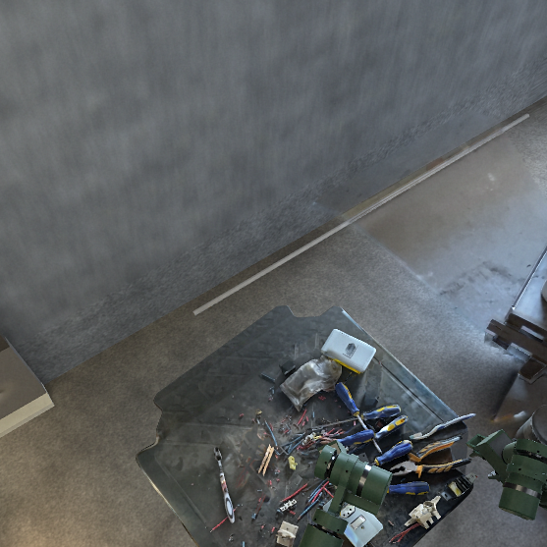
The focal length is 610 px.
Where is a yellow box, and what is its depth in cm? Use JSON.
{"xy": [356, 350], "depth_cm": 153.8}
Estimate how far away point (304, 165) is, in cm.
232.8
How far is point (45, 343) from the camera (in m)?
2.193
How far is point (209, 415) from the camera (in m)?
1.524
